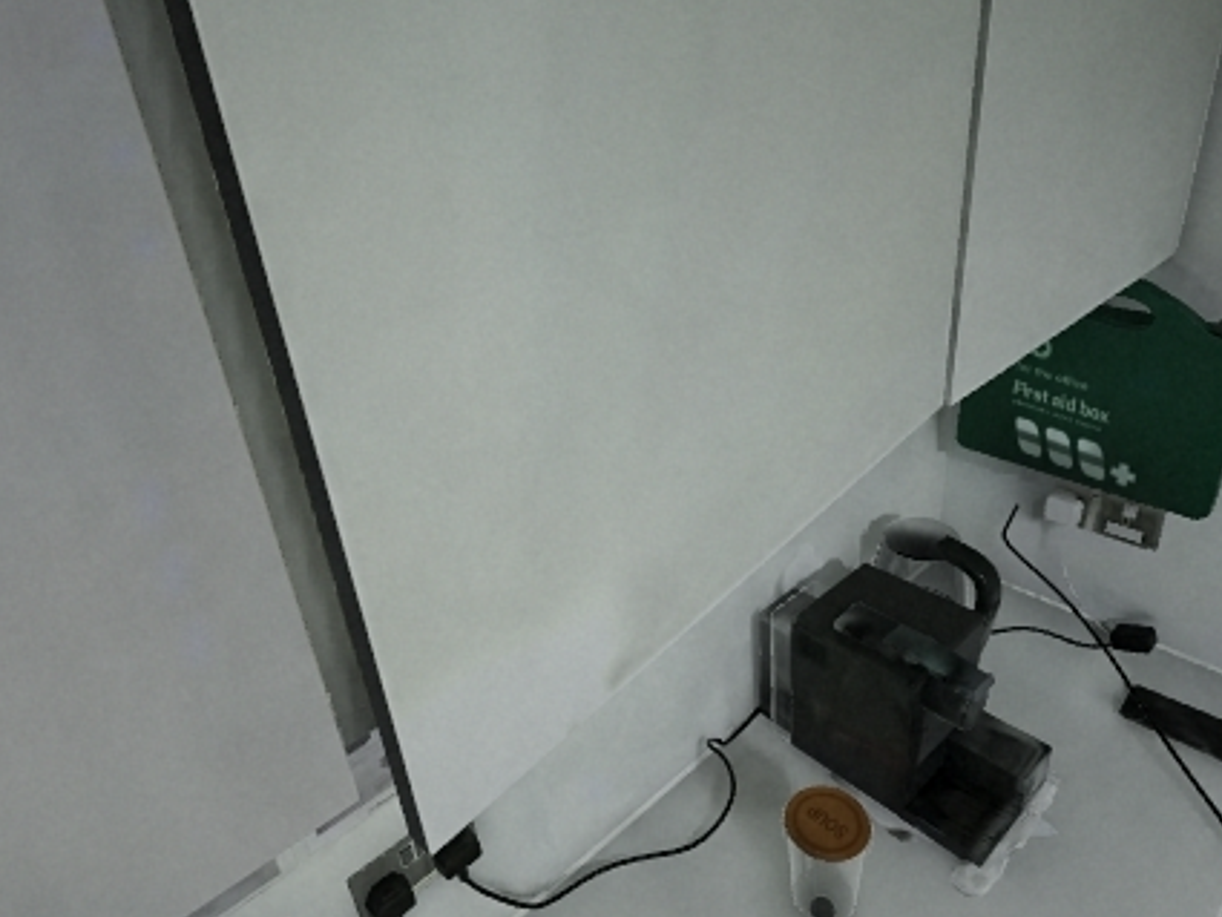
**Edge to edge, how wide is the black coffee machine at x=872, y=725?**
38.6 centimetres

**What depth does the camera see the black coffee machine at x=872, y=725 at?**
106.5 centimetres

